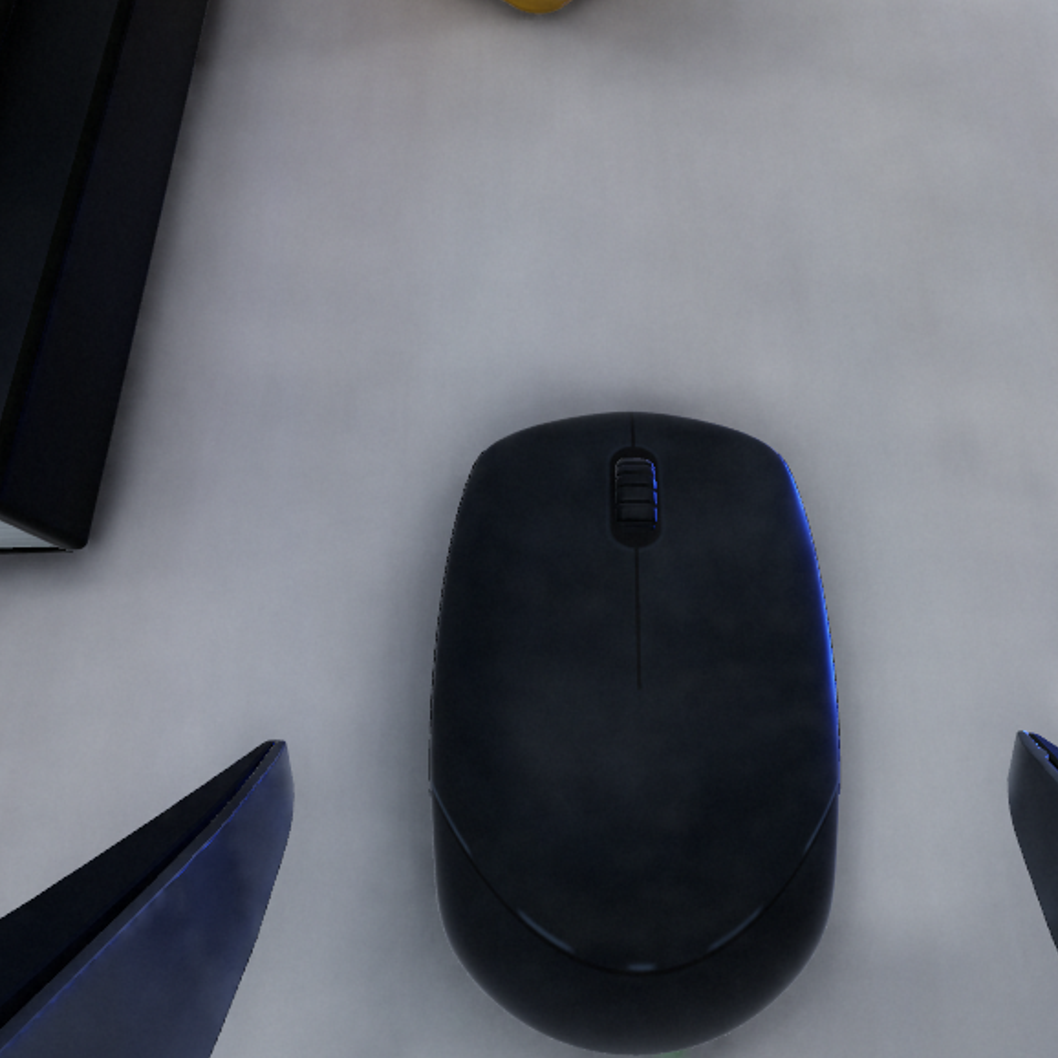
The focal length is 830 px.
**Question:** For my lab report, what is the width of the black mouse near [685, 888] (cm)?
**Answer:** 5.9 centimeters

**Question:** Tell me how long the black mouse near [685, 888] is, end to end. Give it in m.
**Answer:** 0.093 meters

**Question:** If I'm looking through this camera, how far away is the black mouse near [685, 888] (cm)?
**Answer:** 10.4 centimeters

